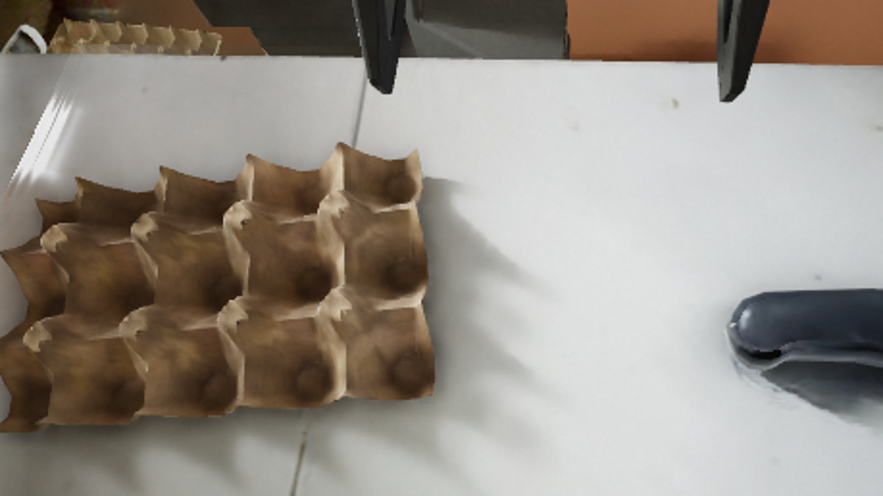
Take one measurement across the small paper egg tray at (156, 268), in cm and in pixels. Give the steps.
Physical size ~ 21.3 cm
Opposite edges: (27, 301), (428, 266)
Size in the image = sqrt((428 - 27)**2 + (301 - 266)**2) = 403 px
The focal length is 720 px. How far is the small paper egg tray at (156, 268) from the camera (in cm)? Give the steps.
Distance = focal length * physical size / size in the image = 720 * 21.3 / 403 = 38.1 cm
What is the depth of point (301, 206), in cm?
37.8
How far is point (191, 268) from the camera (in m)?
0.357
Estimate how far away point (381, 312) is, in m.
0.320
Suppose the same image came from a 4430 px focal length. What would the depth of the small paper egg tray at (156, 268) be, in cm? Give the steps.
Distance = focal length * physical size / size in the image = 4430 * 21.3 / 403 = 234.1 cm
